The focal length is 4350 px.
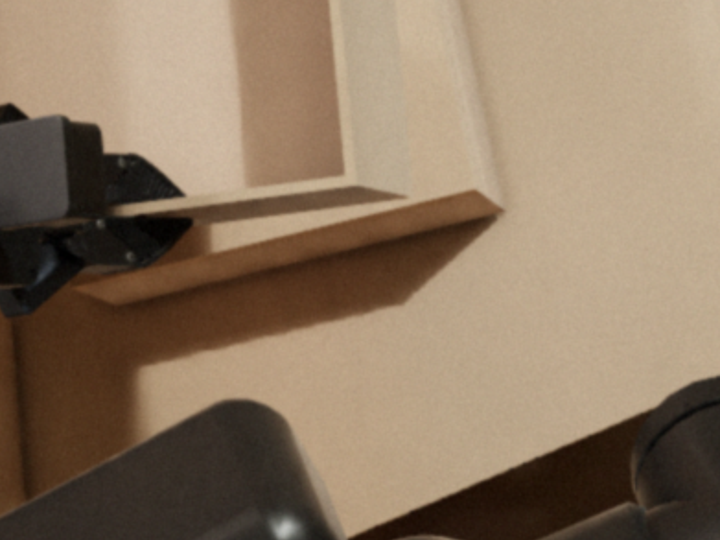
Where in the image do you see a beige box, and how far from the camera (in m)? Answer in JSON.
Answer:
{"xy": [431, 214], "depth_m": 2.431}

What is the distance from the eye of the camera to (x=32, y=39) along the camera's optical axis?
2237 mm

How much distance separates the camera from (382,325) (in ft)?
8.146

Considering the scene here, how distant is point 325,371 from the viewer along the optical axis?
2487 mm

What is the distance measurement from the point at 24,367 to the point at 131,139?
0.340 m

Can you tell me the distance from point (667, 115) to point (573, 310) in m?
0.123

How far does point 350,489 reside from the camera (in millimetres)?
2477

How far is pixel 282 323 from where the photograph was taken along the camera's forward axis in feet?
8.184

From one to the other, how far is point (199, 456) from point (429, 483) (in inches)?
29.38

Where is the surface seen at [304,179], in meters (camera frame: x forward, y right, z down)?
(2.181, -0.028, -0.045)

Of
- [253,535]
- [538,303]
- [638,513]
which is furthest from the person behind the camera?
[538,303]

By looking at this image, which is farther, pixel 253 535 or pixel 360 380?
pixel 360 380

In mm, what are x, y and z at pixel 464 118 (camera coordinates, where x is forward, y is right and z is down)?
(2401, 58, -83)

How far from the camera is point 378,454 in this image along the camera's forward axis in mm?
2476

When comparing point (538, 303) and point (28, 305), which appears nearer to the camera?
point (28, 305)

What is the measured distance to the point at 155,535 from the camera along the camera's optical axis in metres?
1.705

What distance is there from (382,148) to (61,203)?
0.802 ft

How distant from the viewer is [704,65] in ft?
8.079
